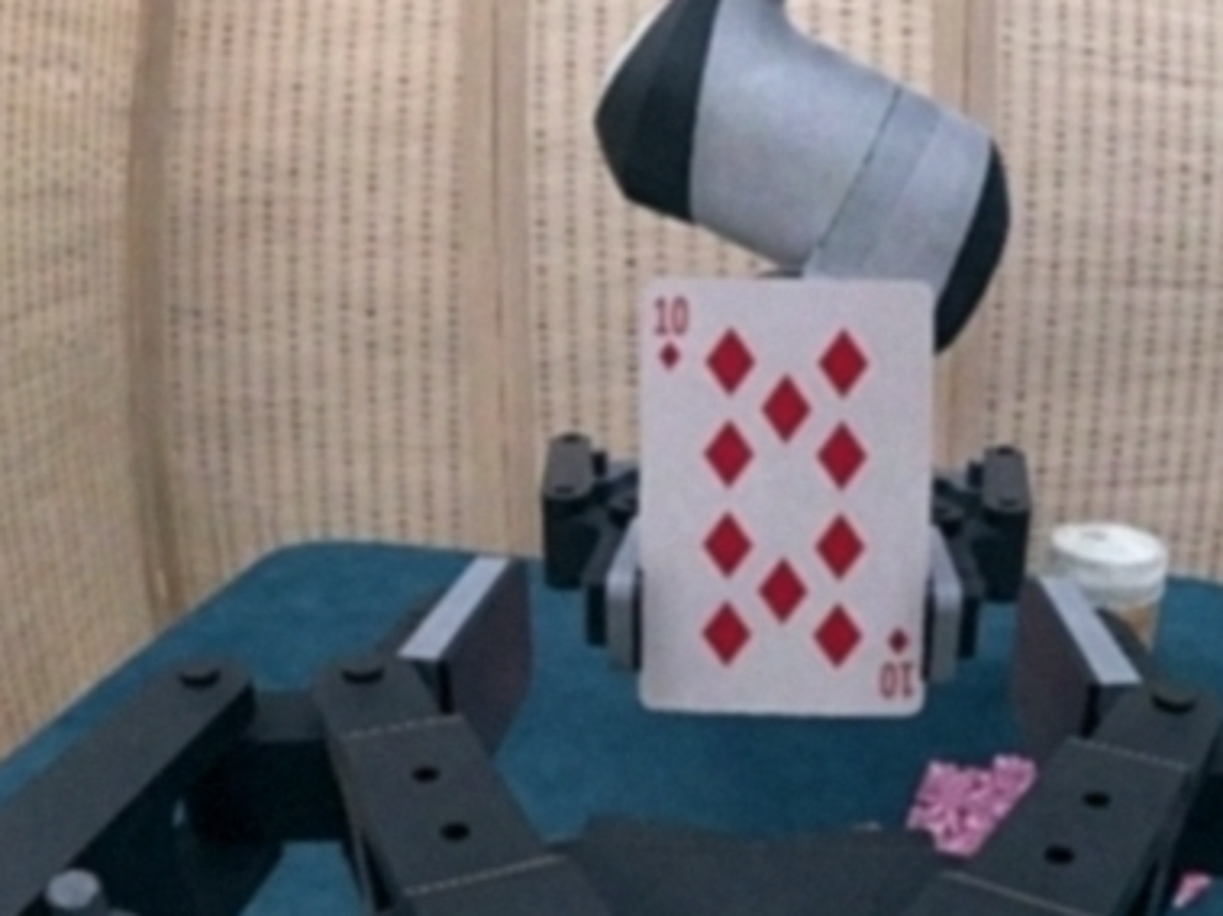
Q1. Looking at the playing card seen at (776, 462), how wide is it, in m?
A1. Probably around 0.057m.

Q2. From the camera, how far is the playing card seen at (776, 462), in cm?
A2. I'd say 20.0cm.

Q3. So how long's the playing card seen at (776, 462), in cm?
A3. I'd say 8.7cm.

